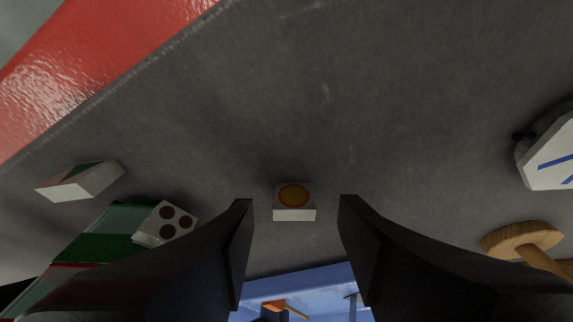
**Question:** depth check: the surface at (404,241) vs the white block located at (292,204), which is farther
**Answer:** That would be the white block located at (292,204).

**Question:** depth check: the small block located at (82,187) vs the surface at (8,181), which is farther
**Answer:** That would be the surface at (8,181).

**Question:** depth check: the surface at (256,238) vs the surface at (356,165), which is farther
**Answer:** That would be the surface at (256,238).

**Question:** depth check: the surface at (154,169) vs the surface at (288,91), which is farther
**Answer:** That would be the surface at (154,169).

**Question:** Estimate how far from the lens the surface at (62,168) is. (in inches)
**Answer:** That's 4.9 inches.

**Question:** What's the 3D distance the surface at (62,168) to the small block located at (82,187)? (in inches)
**Answer:** It comes to 2.0 inches.

